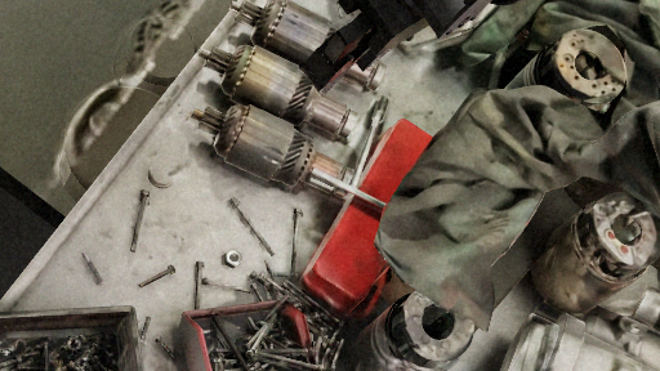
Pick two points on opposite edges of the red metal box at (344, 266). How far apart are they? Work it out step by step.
Actual span: about 10.3 cm
Edge pixels: (324, 302), (380, 207)
Span in pixels = sqrt((380 - 324)^2 + (302 - 207)^2) = 110 px
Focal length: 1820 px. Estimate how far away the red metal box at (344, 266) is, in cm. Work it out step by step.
Distance = focal length * actual span / span in pixels = 1820 * 10.3 / 110 = 170.4 cm
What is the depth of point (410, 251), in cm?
159.9
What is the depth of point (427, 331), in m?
1.63
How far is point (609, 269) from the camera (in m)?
1.69
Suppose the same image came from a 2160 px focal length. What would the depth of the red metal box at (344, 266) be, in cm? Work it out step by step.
Distance = focal length * actual span / span in pixels = 2160 * 10.3 / 110 = 202.3 cm
